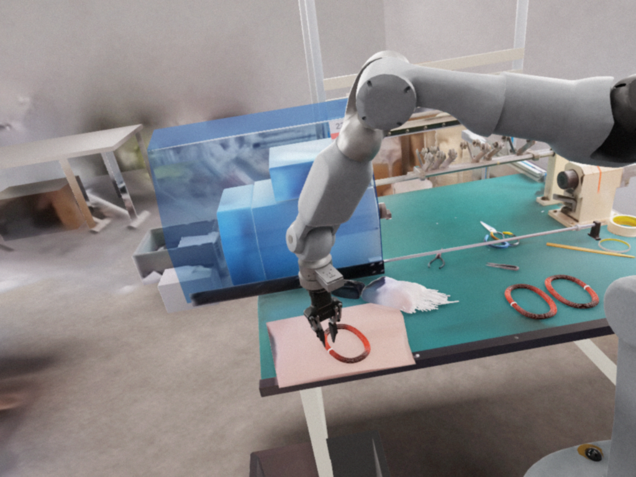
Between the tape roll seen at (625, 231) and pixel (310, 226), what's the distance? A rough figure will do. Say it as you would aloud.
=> one hundred ten centimetres
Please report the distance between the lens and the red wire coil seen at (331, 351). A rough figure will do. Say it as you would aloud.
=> one hundred three centimetres
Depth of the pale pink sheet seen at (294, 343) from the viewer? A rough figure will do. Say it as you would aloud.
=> one hundred nine centimetres
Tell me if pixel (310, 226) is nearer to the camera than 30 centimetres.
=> no
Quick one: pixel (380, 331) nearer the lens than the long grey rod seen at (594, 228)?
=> yes
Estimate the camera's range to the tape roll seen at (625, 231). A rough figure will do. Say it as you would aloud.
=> one hundred thirty centimetres
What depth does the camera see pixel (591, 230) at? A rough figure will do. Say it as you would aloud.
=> one hundred thirty-three centimetres
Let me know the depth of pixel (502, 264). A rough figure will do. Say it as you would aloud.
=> one hundred twenty-six centimetres
